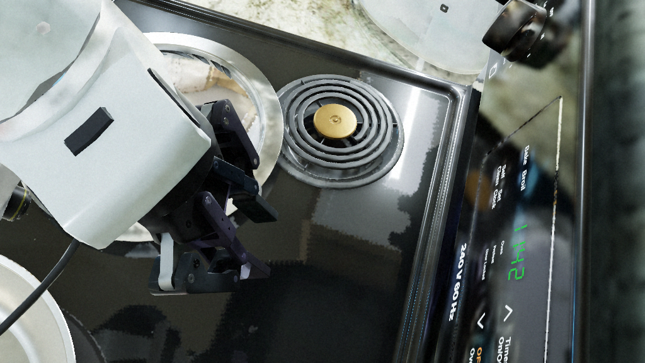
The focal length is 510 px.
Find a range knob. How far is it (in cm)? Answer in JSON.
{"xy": [510, 36], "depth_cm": 47.2}
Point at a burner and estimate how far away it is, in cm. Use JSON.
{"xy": [336, 118], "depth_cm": 66.5}
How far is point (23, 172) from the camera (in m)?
0.202
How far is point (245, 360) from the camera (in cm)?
51.0
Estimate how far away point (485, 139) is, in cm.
46.1
